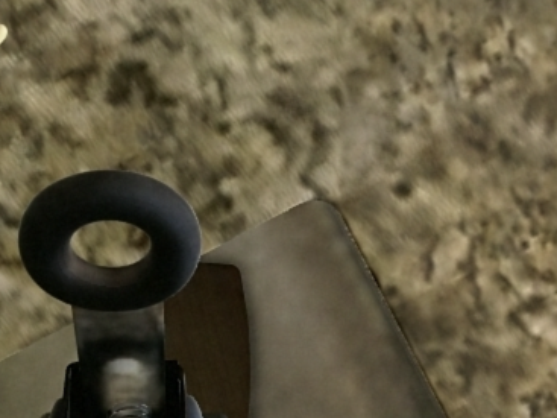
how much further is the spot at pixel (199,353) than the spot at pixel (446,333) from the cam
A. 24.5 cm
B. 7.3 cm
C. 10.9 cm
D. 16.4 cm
D
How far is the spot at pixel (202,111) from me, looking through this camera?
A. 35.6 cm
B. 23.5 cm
B
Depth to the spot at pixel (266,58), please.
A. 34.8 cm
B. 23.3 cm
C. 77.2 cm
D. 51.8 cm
B
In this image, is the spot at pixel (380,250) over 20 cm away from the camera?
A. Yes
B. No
A
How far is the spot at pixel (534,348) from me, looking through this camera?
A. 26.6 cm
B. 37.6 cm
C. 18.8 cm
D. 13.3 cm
A
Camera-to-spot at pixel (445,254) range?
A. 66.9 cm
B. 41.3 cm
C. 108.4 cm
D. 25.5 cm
D
